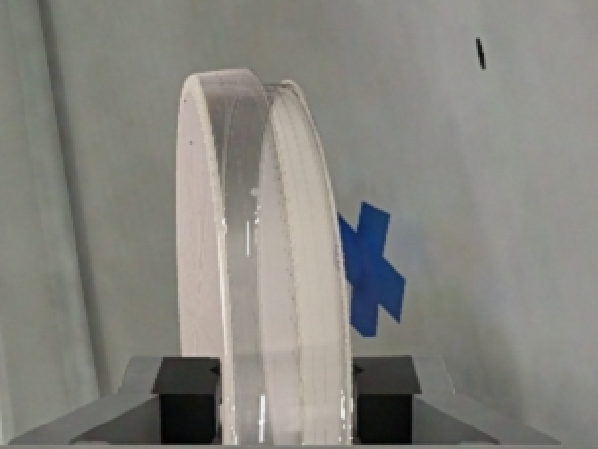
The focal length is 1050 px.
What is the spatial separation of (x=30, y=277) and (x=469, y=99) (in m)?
0.236

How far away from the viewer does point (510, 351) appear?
0.173 meters

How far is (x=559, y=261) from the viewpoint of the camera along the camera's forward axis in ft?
0.528

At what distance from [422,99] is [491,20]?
0.023 m

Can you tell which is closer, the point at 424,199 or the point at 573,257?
the point at 573,257

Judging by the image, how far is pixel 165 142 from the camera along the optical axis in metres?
0.297

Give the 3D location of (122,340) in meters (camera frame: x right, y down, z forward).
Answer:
(-0.059, 0.038, 0.353)

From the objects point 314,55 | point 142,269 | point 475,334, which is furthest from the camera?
point 142,269

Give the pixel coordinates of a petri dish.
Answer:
(253,326)

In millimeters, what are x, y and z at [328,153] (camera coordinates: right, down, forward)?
(6, -15, 217)

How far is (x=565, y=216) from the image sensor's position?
15.8 cm

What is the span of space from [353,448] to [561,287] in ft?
0.179

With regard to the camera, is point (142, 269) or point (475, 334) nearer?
point (475, 334)

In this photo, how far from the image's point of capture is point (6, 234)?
369mm

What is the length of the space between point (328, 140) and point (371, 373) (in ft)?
0.222

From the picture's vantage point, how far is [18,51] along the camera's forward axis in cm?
37.8

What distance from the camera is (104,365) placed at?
37.3cm

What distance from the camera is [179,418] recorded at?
157mm
